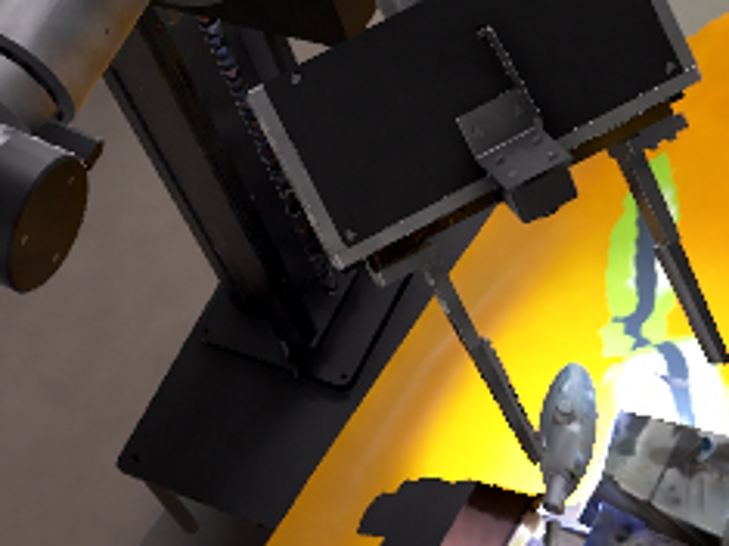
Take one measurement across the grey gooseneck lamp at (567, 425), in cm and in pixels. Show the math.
Real span ≈ 7.2 cm
Endpoints: (567, 363), (567, 495)
Span in pixels = 495 - 363 = 132 px
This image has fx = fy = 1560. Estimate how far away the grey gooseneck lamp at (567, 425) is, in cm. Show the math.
Distance = focal length * real span / span in pixels = 1560 * 7.2 / 132 = 85.1 cm
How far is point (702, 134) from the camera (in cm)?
117.6
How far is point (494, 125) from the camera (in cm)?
60.1
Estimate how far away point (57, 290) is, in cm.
221.8
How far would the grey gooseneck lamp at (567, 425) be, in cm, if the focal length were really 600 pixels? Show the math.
Distance = focal length * real span / span in pixels = 600 * 7.2 / 132 = 32.7 cm
